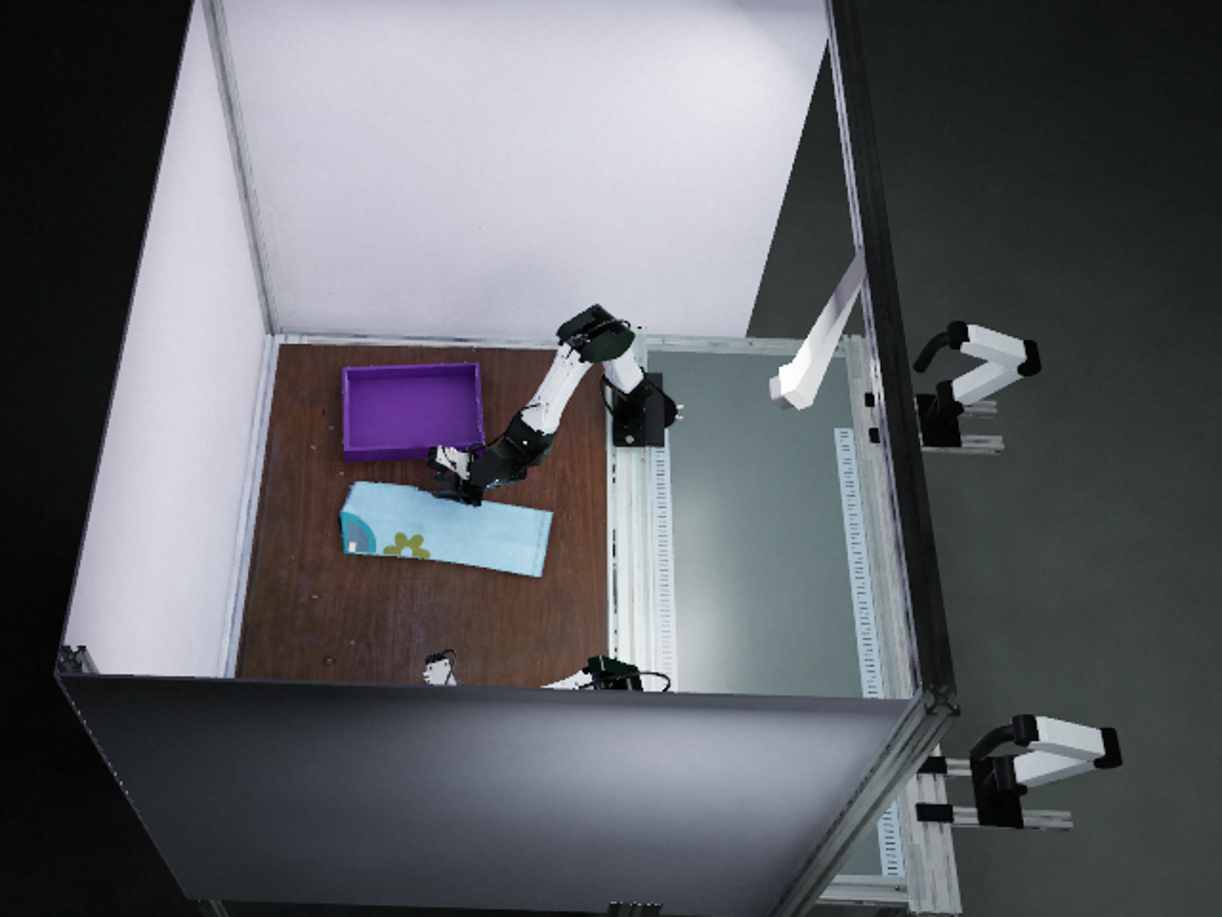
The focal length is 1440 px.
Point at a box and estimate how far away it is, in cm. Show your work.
Pixel: (440, 415)
Edge pixels: (343, 414), (483, 409)
Size in pixels = √((483 - 343)² + (414 - 409)²) = 140 px
Physical size ≈ 29.3 cm
Distance = focal length · physical size / size in pixels = 1440 · 29.3 / 140 = 301.4 cm
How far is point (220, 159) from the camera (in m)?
2.615
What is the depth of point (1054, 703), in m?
3.530
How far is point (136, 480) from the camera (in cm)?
207.9
